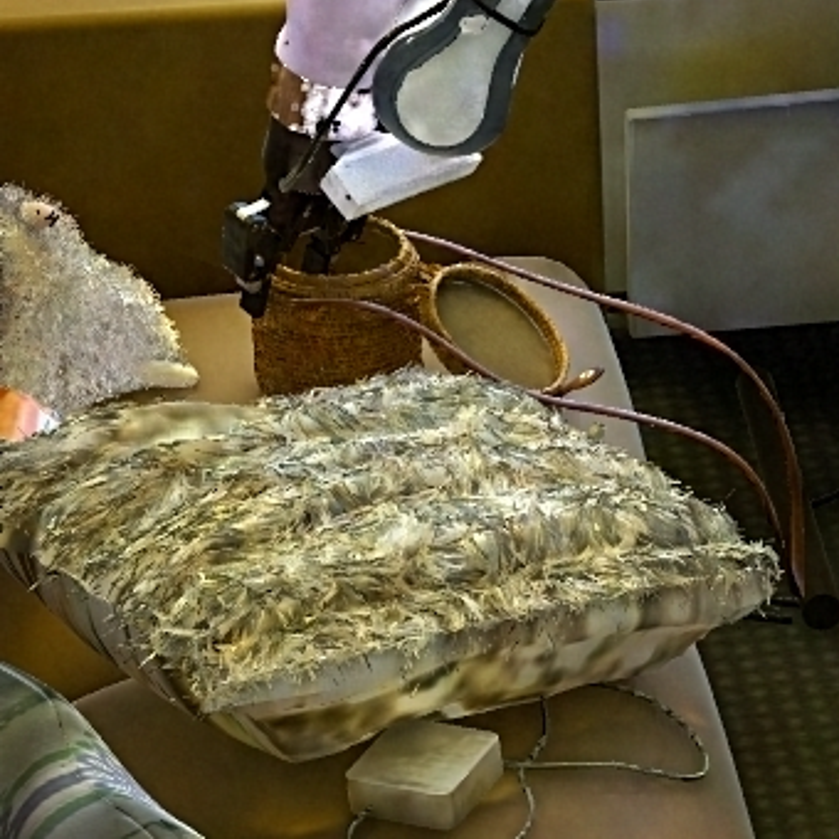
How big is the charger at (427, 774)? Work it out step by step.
Real span: about 8.9 cm
Edges: (358, 762), (490, 785)
Apparent span = sqrt((490 - 358)^2 + (785 - 762)^2) = 134 px
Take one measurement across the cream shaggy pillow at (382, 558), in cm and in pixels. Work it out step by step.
Real span: about 47.4 cm
Edges: (44, 602), (727, 514)
Apparent span = sqrt((727 - 44)^2 + (602 - 514)^2) = 689 px
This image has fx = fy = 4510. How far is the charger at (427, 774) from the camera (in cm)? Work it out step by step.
Distance = focal length * real span / apparent span = 4510 * 8.9 / 134 = 299.5 cm
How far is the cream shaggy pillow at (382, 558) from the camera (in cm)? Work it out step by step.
Distance = focal length * real span / apparent span = 4510 * 47.4 / 689 = 310.3 cm
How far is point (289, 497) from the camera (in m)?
3.067
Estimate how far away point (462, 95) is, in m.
3.220
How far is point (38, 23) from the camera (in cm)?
367.6
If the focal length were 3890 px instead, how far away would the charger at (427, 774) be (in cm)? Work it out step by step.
Distance = focal length * real span / apparent span = 3890 * 8.9 / 134 = 258.4 cm
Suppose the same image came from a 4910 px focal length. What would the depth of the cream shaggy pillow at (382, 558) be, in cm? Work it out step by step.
Distance = focal length * real span / apparent span = 4910 * 47.4 / 689 = 337.8 cm
